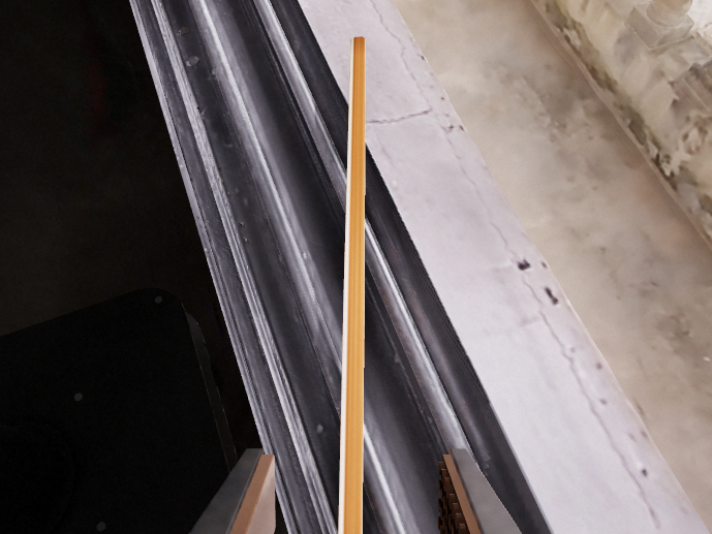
Operator question: how far should I jog the arm left/right and up/down to center on the spot at (582, 343)? A rough figure will do. Spell it out.
Answer: four inches to the right, one inch up
Does the spot at (411, 442) appear on the left or right relative to the tool tip?
Answer: right
Along the approach vector, what's the offset from the TCP to the spot at (582, 343)? A rough figure will do. Spell it out.
Answer: four inches
